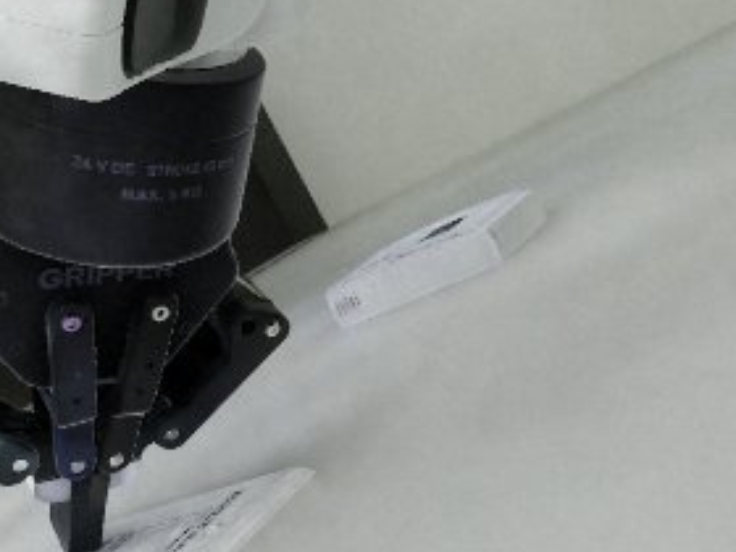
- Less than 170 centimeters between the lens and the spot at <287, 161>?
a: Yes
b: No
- b
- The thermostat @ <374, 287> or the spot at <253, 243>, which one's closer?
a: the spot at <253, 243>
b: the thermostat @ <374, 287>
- b
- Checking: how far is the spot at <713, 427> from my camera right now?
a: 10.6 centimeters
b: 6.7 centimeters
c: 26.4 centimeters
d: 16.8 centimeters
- d
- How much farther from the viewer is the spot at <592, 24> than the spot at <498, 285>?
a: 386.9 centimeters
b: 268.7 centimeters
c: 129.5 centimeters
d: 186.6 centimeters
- c
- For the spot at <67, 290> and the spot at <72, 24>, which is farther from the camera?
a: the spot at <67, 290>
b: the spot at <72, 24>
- a
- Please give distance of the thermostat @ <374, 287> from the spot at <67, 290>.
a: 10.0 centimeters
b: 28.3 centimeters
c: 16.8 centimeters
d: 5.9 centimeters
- b
